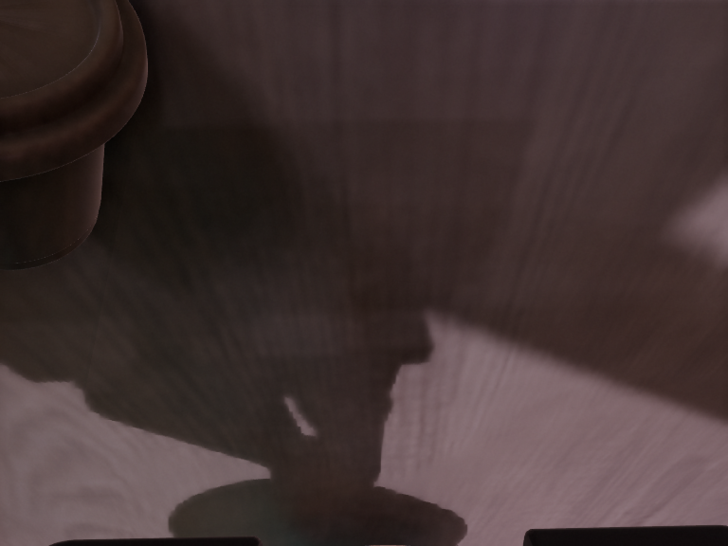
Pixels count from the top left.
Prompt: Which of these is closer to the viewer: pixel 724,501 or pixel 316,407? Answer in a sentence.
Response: Measured from the camera, the closer of pixel 724,501 and pixel 316,407 is pixel 316,407.

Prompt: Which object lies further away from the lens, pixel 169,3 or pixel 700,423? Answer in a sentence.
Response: Of the pair pixel 169,3 and pixel 700,423, the one farther out is pixel 700,423.

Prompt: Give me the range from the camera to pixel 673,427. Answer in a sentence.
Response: Pixel 673,427 sits 5.8 inches from the camera.

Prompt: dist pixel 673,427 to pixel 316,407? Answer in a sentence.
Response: The distance separating pixel 673,427 and pixel 316,407 is roughly 3.7 inches.

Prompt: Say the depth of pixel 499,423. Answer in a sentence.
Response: Along the camera's viewing axis, pixel 499,423 is 5.6 inches out.

